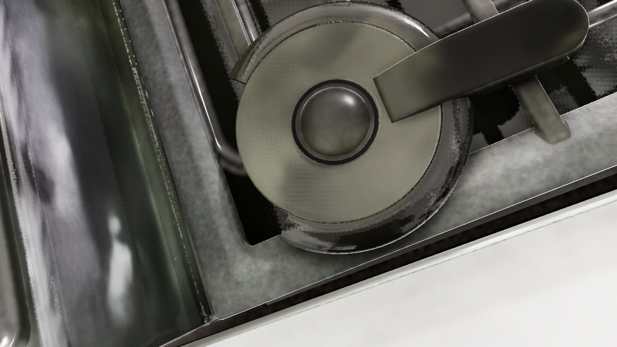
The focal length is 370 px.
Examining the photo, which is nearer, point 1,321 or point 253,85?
point 1,321

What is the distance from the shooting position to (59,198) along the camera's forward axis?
5.69 inches

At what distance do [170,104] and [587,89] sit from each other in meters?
0.20

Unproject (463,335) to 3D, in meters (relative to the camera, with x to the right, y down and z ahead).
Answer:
(0.069, 0.073, 0.169)

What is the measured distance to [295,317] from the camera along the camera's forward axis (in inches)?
7.37

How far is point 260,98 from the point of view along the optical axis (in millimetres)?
162

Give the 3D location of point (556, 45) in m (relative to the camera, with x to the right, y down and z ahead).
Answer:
(0.089, -0.046, 0.133)

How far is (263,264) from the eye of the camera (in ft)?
0.53

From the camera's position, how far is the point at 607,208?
6.41 inches

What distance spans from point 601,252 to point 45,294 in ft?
0.70

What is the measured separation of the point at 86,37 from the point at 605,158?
0.813 feet

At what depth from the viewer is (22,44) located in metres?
0.16

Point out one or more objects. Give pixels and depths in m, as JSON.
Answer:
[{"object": "round lid", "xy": [372, 168], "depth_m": 0.148}, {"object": "stovetop", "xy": [542, 166], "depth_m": 0.141}]

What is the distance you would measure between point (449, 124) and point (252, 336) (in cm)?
14.0

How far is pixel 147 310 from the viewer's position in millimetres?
161

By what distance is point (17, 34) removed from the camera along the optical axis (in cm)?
15.8

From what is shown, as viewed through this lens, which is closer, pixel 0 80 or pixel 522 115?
pixel 0 80
